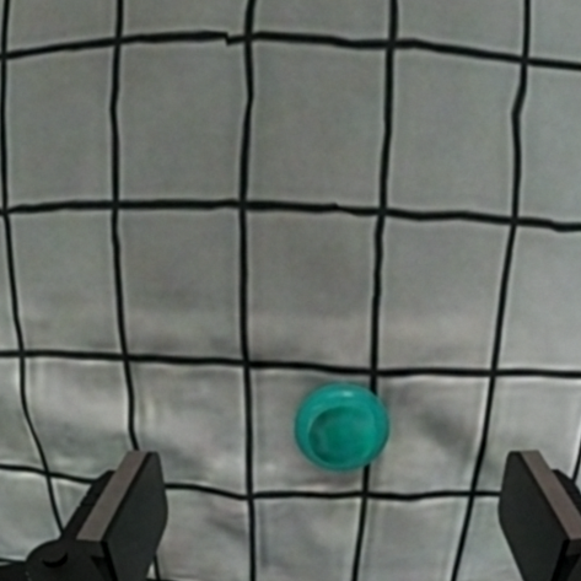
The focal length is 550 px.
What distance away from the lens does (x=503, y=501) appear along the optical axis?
12.2cm

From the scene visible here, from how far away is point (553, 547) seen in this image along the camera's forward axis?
8.9 cm

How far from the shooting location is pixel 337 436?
15.7 cm

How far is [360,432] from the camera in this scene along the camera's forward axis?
15.6 centimetres

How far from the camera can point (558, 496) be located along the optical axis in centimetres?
9.8

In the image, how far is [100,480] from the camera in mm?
117

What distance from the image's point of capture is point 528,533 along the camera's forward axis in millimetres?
102

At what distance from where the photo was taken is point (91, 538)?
9.1 cm

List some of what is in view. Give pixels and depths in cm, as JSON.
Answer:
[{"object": "teal round disc", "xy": [354, 412], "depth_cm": 15.6}]
